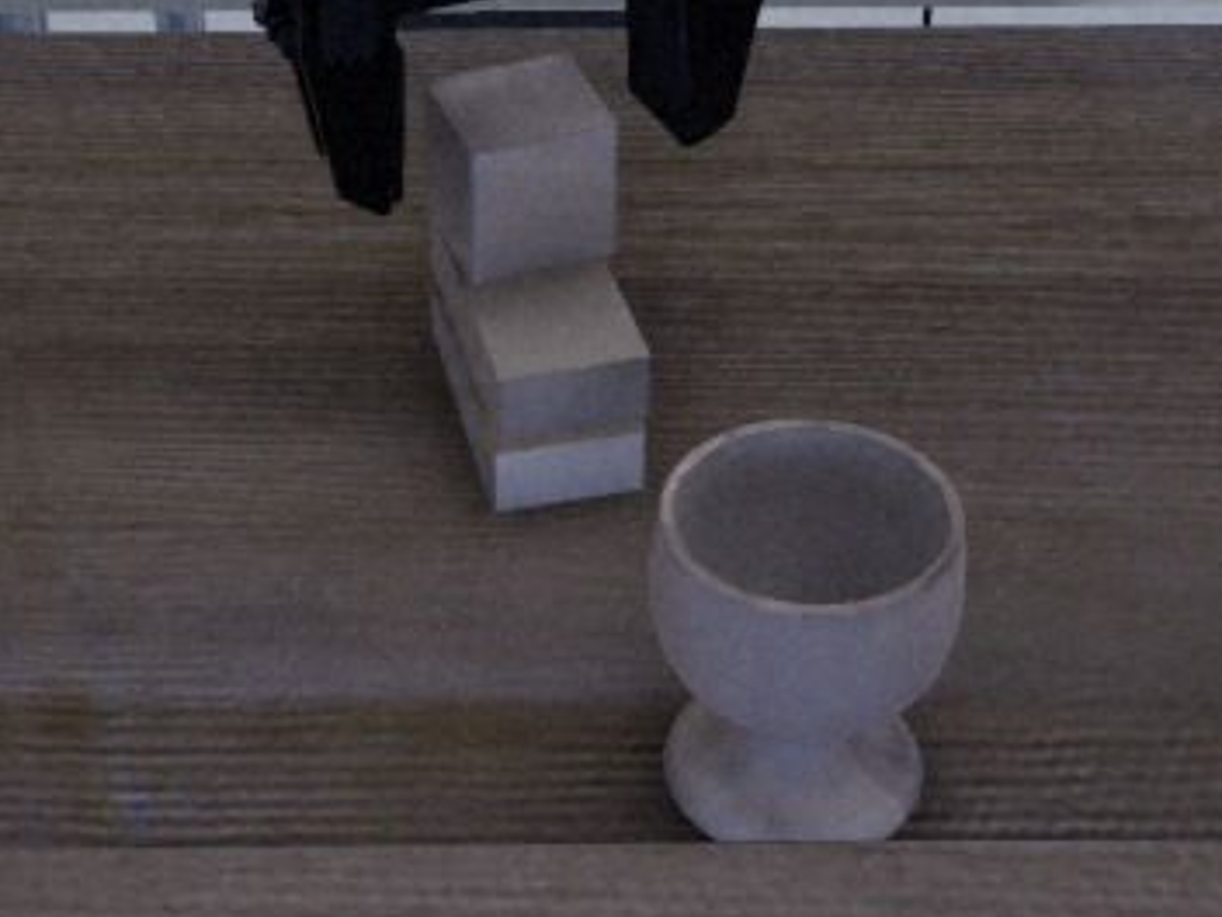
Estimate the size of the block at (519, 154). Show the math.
Physical size ≈ 4.1 cm
Edges: (502, 66), (543, 270)
Apparent size = √((543 − 502)² + (270 − 66)²) = 208 px
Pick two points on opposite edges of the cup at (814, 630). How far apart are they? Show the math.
Physical size ≈ 4.6 cm
Edges: (656, 630), (958, 630)
Apparent size = 958 − 656 = 302 px
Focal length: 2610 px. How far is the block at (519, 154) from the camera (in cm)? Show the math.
Depth = focal length × physical size ÷ apparent size = 2610 × 4.1 ÷ 208 = 51.4 cm
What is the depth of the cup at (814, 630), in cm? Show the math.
Depth = focal length × physical size ÷ apparent size = 2610 × 4.6 ÷ 302 = 39.8 cm
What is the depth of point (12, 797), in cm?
44.3
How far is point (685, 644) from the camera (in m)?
0.403
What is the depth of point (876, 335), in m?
0.536
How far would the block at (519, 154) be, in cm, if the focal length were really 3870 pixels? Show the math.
Depth = focal length × physical size ÷ apparent size = 3870 × 4.1 ÷ 208 = 76.3 cm
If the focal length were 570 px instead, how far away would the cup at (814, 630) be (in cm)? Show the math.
Depth = focal length × physical size ÷ apparent size = 570 × 4.6 ÷ 302 = 8.7 cm
